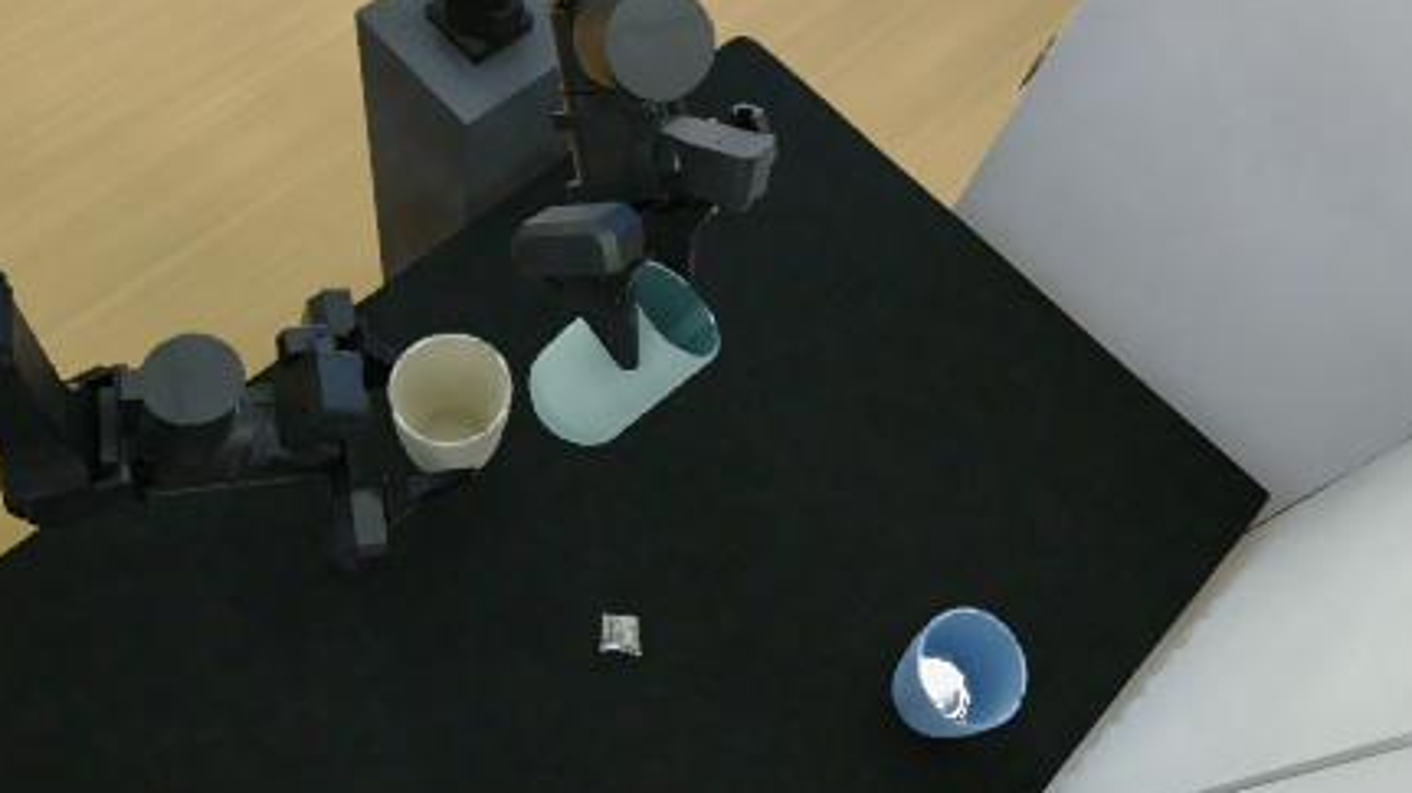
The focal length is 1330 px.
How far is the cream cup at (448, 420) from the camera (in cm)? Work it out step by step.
Physical size ≈ 8.7 cm
Edges: (448, 334), (448, 468)
Size in the image = 468 − 334 = 134 px
Depth = focal length × physical size ÷ size in the image = 1330 × 8.7 ÷ 134 = 86.4 cm
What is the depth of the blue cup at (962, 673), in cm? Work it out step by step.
Physical size ≈ 8.9 cm
Edges: (895, 673), (1025, 673)
Size in the image = 1025 − 895 = 130 px
Depth = focal length × physical size ÷ size in the image = 1330 × 8.9 ÷ 130 = 91.1 cm
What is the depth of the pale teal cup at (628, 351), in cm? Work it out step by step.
Physical size ≈ 11.8 cm
Edges: (543, 419), (699, 295)
Size in the image = √((699 − 543)² + (419 − 295)²) = 199 px
Depth = focal length × physical size ÷ size in the image = 1330 × 11.8 ÷ 199 = 78.9 cm
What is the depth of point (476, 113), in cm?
103.7
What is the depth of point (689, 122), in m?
0.747
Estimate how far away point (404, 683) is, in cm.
93.4
